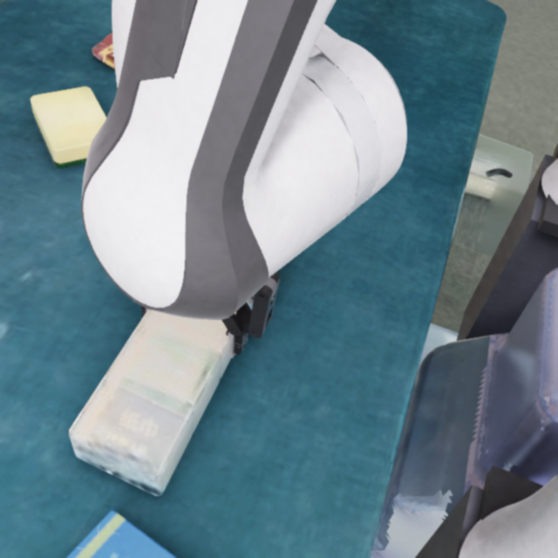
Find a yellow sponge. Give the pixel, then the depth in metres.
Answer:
(78, 112), 0.769 metres

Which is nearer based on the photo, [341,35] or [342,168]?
[342,168]

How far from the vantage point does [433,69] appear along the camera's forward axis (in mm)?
971

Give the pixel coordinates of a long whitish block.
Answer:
(125, 406)

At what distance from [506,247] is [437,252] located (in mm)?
229

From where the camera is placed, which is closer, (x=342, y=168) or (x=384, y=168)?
(x=342, y=168)

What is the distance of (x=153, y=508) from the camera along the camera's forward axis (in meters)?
0.50

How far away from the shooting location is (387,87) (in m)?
0.33

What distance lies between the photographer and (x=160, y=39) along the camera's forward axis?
22.2 cm

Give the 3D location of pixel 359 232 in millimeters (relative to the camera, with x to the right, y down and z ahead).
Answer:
(89, -52, 727)

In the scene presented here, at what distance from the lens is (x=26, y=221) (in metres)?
0.69

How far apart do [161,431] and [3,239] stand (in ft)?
0.99

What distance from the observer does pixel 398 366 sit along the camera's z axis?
2.014 feet

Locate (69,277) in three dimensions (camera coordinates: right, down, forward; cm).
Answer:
(-20.5, -0.1, 64.1)

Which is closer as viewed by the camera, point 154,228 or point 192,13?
point 192,13

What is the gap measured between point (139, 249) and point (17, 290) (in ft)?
1.31

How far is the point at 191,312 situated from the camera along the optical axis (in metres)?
0.29

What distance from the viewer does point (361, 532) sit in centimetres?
50.8

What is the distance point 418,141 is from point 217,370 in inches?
18.07
